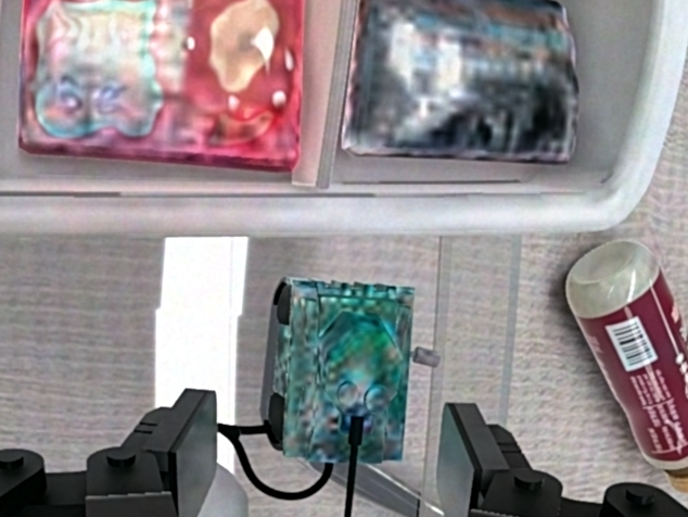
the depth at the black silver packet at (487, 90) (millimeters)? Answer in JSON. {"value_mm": 127}
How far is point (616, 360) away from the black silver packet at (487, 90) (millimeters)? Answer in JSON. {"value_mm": 263}
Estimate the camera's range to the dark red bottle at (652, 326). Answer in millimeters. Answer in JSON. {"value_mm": 331}
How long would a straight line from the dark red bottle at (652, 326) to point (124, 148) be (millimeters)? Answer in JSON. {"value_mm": 299}
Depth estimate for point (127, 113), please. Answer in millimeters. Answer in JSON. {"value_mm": 110}
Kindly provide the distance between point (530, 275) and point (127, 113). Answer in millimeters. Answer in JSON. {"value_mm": 294}
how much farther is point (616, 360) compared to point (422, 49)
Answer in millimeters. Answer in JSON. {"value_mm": 223}
